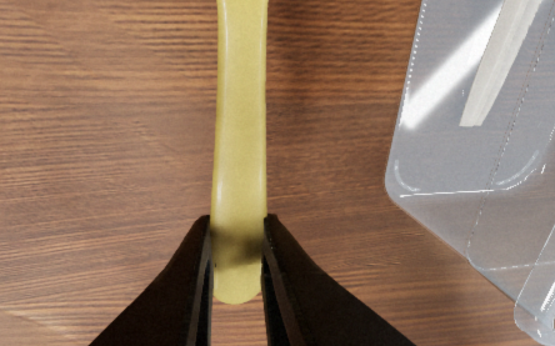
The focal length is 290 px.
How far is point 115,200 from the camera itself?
145 millimetres

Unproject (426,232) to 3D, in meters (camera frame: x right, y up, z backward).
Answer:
(0.101, -0.044, -0.218)

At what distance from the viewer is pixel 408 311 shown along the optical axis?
24.6 centimetres

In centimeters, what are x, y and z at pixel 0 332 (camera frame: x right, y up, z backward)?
(-17.9, -10.3, -15.0)

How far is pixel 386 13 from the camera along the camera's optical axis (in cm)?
15.6

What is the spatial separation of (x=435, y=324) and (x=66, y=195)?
30.0 centimetres

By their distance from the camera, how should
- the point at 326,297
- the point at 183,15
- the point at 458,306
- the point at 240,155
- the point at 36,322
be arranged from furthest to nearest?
1. the point at 458,306
2. the point at 36,322
3. the point at 183,15
4. the point at 240,155
5. the point at 326,297

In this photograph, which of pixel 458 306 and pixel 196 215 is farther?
pixel 458 306

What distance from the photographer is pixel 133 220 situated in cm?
15.2

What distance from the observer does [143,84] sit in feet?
0.43

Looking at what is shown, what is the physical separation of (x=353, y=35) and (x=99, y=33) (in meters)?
0.12

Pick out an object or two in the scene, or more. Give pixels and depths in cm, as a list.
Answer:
- cream yellow fork [241, 215]: 8.9 cm

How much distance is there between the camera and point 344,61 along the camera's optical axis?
0.16m

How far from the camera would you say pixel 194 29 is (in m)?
0.13

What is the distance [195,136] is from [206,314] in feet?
0.31

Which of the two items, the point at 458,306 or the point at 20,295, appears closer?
the point at 20,295

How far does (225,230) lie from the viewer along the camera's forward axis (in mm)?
90
